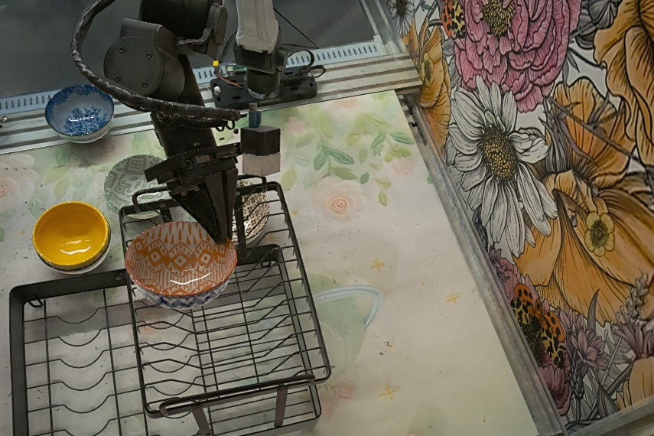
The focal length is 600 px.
Query: How wide is the yellow bowl located at column 86, row 229, for grasping purposes?
(A) 2.7 centimeters
(B) 22.5 centimeters
(C) 5.5 centimeters
(D) 11.1 centimeters
Result: D
Query: Okay, the yellow bowl located at column 86, row 229 versus the patterned bowl located at column 201, row 270: which one's closer to the camera?
(A) the yellow bowl
(B) the patterned bowl
Result: B
Query: How far does the camera sit from the black dish rack?
(A) 280.6 centimeters
(B) 86.5 centimeters
(C) 155.8 centimeters
Result: B
